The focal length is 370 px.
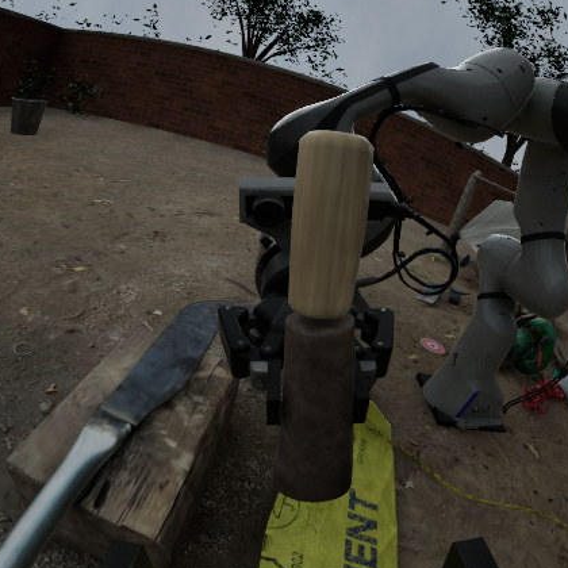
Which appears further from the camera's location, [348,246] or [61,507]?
[61,507]

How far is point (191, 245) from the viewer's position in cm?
115.9

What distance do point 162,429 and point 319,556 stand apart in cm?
22.5

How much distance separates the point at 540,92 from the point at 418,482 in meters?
0.654

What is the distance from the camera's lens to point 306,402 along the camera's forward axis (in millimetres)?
192

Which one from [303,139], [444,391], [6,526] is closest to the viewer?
[303,139]

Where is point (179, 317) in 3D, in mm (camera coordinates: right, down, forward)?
(-160, 50, 544)

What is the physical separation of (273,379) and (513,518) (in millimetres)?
601

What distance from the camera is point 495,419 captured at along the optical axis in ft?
2.350

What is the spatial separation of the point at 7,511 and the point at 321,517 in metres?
0.370

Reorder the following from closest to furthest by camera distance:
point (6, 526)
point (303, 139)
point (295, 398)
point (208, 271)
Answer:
point (303, 139) → point (295, 398) → point (6, 526) → point (208, 271)

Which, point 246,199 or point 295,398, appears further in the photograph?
point 246,199

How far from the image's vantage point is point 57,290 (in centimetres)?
68.5

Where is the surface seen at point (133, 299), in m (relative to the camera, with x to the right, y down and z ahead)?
(-0.329, 0.033, 0.757)

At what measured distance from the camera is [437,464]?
0.570m

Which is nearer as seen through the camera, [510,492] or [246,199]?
[246,199]

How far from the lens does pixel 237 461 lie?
0.467 meters

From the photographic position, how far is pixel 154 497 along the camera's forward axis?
270mm

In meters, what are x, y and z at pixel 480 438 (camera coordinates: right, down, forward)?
(0.422, 0.332, 0.663)

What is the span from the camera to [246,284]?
1.018 meters

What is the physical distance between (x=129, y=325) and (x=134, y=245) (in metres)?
0.432

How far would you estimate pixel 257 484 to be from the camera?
0.441 meters

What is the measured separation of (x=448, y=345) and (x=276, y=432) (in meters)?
0.729
